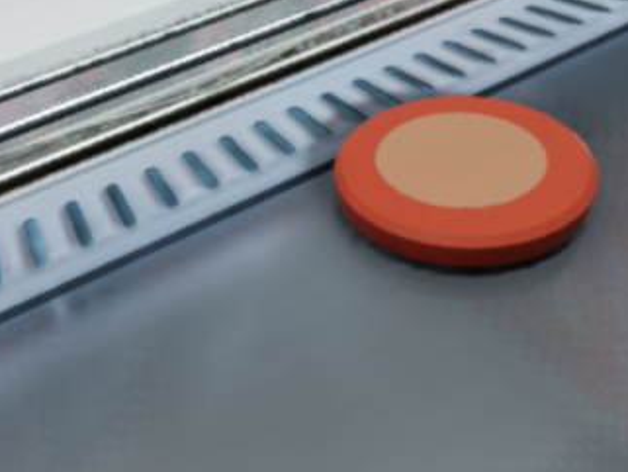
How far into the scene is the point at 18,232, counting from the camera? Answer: Maybe 12.7 centimetres.
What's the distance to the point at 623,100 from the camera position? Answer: It's about 14.8 centimetres away.
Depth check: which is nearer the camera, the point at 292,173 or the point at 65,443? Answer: The point at 65,443 is the nearer one.
